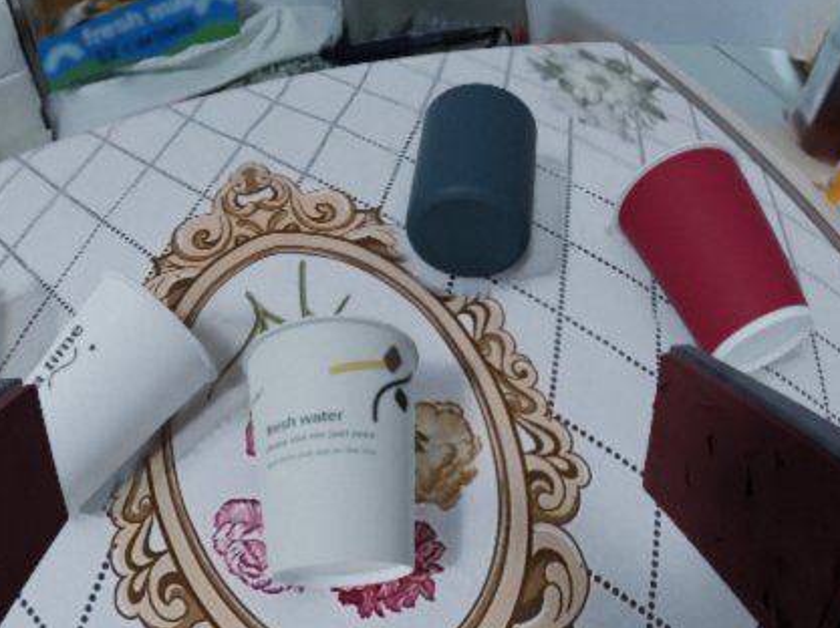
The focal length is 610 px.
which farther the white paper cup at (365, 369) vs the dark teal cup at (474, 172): dark teal cup
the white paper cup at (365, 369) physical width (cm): 5.8
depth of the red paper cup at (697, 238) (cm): 26.9
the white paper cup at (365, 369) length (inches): 4.2
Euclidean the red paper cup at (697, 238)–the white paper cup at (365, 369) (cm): 18.6
